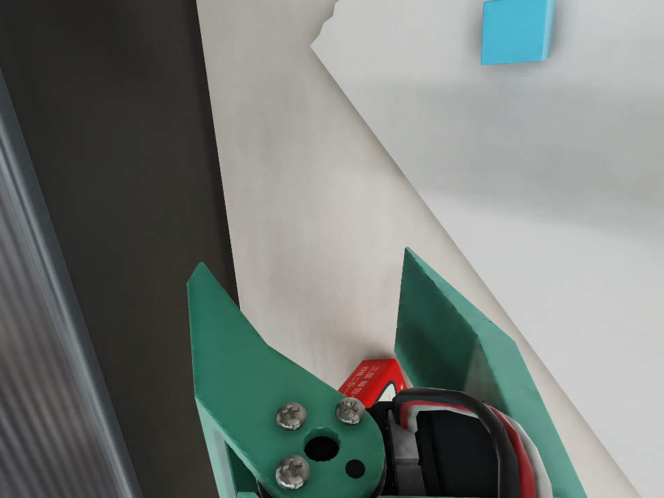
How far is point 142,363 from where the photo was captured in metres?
0.263

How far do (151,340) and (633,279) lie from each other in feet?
0.835

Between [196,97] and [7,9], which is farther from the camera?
[196,97]

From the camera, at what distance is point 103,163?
217 millimetres

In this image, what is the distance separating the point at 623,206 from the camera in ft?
0.537

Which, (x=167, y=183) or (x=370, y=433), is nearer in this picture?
(x=370, y=433)

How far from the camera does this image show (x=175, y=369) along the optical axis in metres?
0.287

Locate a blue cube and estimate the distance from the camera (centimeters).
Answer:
[502,31], 14.6 centimeters

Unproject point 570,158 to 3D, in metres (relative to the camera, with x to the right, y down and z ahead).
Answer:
(0.093, -0.035, 0.167)

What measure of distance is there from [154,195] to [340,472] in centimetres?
22.0

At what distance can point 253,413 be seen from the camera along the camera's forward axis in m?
0.072

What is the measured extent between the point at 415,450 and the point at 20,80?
0.684 feet

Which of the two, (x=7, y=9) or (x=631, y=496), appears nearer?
(x=7, y=9)

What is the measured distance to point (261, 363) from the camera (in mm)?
82

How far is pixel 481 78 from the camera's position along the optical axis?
173 mm

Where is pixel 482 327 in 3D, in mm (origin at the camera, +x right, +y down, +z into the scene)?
(32, 17, 90)

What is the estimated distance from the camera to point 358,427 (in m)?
0.069

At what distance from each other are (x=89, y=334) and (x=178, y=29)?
173mm
